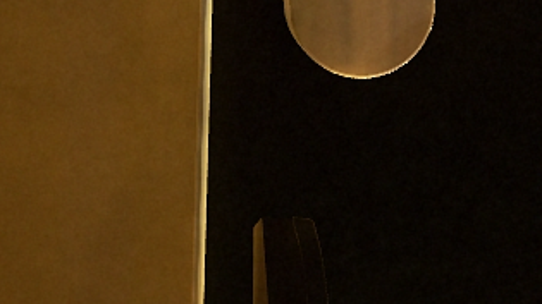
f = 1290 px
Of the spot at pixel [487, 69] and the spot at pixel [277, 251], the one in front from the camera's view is the spot at pixel [277, 251].
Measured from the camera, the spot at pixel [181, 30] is 8.5 in away.
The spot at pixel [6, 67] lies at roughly 8.5 in from the camera.
